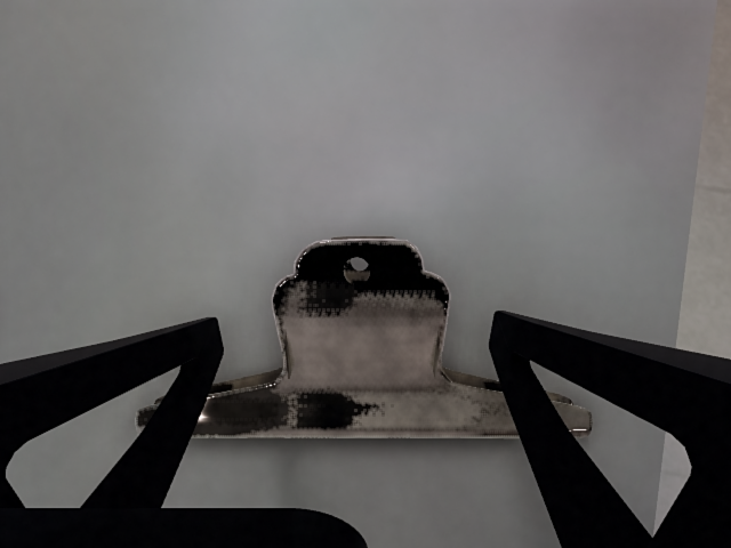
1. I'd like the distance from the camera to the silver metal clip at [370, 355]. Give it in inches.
Roughly 4.4 inches.
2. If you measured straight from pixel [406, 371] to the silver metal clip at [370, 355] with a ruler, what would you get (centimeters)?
Roughly 1.5 centimeters.
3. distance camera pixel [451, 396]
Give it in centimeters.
Roughly 12.0 centimeters.
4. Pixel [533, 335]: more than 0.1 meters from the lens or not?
No.
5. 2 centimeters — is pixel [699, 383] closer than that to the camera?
No.
